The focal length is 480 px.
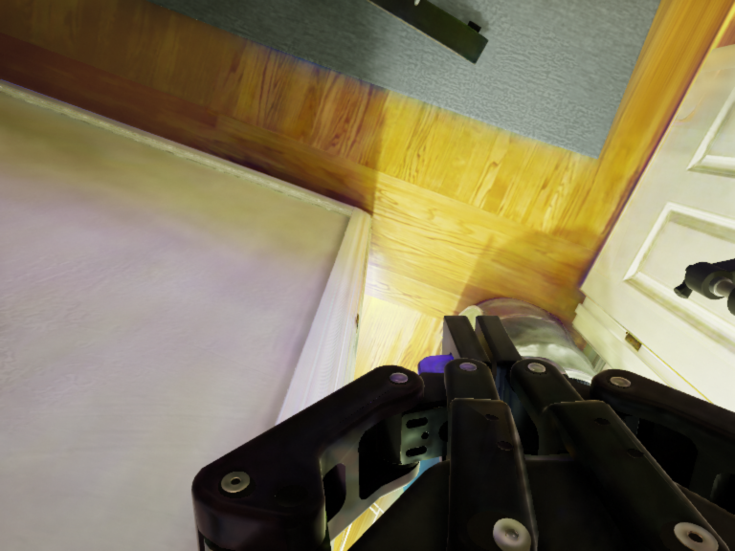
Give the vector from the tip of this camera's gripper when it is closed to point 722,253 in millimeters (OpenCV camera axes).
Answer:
(777, -73, 932)

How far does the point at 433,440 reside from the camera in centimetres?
11.7

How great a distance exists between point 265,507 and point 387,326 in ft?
5.49

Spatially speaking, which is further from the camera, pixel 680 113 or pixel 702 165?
pixel 680 113

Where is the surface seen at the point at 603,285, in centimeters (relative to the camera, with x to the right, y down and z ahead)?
(74.8, 3.2, 152.2)

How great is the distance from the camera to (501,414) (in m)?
0.09

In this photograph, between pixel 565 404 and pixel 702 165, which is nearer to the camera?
pixel 565 404

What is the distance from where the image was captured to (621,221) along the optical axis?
1.55 m

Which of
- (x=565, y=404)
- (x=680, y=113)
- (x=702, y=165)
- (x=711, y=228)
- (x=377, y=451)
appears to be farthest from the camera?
(x=680, y=113)

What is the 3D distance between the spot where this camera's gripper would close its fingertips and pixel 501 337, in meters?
0.02

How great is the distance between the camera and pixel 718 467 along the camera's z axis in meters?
0.10

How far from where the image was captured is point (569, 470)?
89 mm

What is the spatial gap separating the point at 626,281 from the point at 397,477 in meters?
1.50

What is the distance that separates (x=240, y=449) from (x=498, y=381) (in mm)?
73

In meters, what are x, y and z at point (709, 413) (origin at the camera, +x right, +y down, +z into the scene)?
(0.073, 0.030, 0.103)

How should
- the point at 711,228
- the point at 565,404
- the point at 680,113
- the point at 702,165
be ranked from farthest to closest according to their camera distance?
the point at 680,113 → the point at 702,165 → the point at 711,228 → the point at 565,404

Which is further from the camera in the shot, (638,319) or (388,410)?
(638,319)

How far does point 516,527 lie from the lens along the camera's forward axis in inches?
2.65

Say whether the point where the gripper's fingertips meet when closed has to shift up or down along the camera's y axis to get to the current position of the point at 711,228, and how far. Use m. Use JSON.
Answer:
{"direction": "up", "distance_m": 0.139}

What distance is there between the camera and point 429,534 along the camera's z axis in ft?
0.25

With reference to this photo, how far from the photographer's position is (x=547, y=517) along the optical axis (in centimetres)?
7.9

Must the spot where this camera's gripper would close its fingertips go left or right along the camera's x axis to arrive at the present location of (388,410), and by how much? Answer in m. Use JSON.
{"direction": "left", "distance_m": 0.031}

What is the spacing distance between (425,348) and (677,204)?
0.91 m

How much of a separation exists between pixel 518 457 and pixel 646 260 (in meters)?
1.49

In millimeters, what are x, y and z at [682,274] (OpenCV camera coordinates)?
(788, -4, 1200)

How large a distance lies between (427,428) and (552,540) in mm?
44

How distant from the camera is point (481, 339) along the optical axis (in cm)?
15.3
